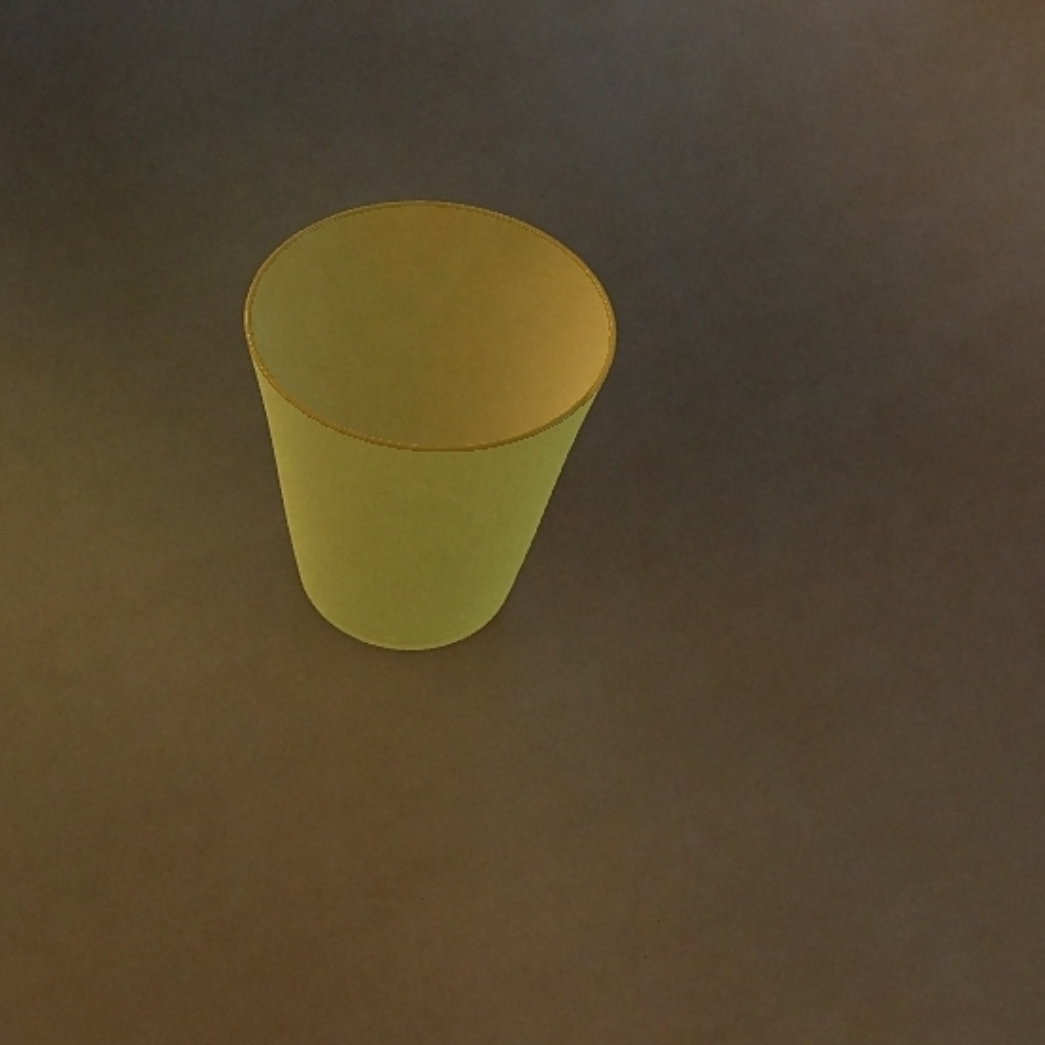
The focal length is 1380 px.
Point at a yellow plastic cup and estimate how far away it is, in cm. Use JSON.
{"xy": [397, 490], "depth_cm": 27.6}
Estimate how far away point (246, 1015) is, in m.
0.279
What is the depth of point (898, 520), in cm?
36.4
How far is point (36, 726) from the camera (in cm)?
32.1
